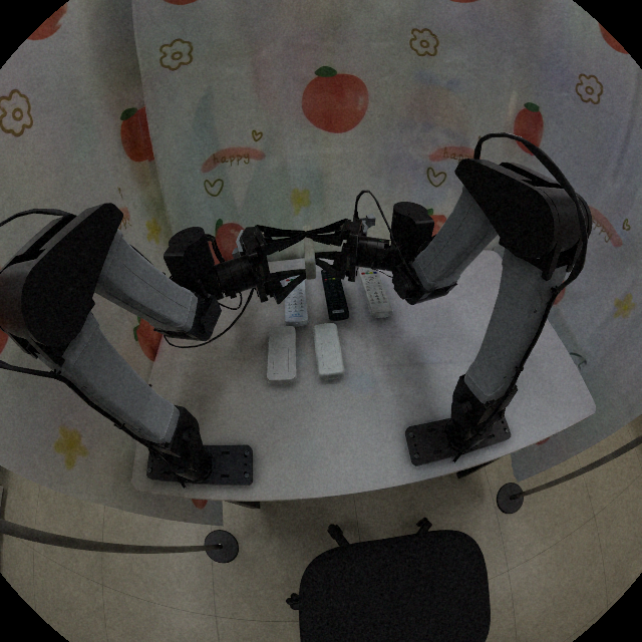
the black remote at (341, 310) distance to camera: 0.61 m
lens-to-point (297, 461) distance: 0.42 m
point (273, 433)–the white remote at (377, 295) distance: 0.38 m
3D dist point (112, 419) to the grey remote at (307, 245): 0.39 m
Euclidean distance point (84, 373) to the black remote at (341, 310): 0.51 m
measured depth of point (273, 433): 0.45 m
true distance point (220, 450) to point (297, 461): 0.13 m
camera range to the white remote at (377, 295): 0.63 m
